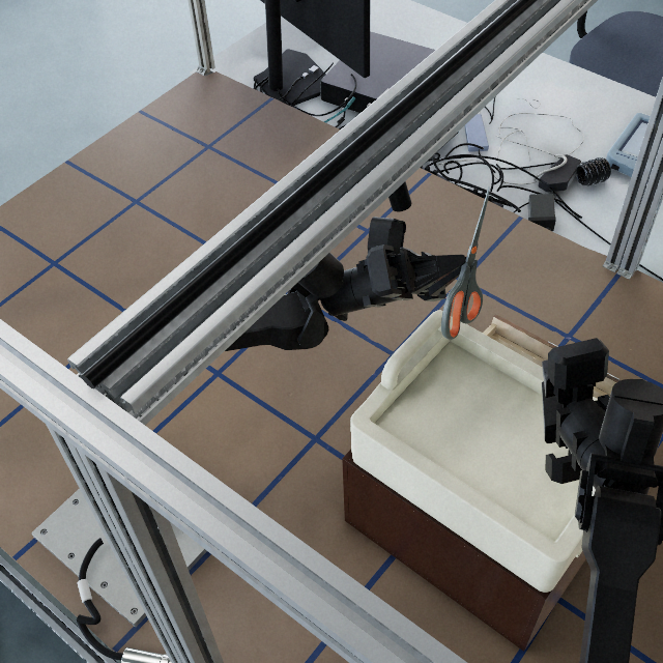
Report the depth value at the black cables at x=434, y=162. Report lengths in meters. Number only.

2.01

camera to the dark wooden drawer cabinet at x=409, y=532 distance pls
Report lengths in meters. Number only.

1.32

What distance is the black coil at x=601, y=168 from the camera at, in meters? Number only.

2.04

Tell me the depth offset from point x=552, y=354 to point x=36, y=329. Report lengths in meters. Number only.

0.81

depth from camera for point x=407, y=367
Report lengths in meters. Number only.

1.27

